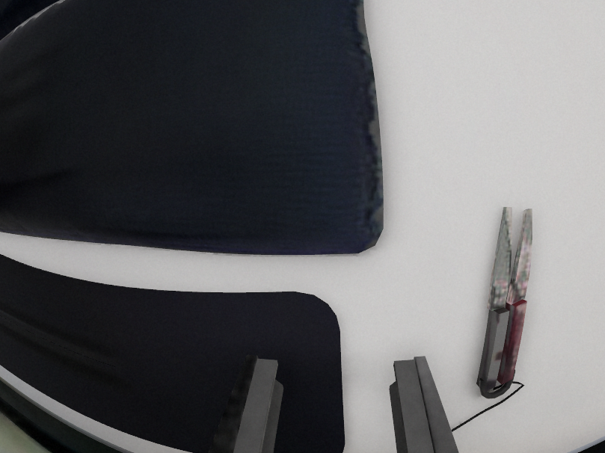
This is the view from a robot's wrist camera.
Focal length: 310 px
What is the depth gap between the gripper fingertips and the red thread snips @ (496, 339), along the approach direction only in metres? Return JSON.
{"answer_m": 0.016}
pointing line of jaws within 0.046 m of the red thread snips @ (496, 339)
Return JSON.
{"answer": false}
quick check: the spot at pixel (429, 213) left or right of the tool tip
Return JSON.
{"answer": "right"}
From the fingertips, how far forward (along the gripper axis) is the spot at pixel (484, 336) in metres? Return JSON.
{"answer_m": 0.024}
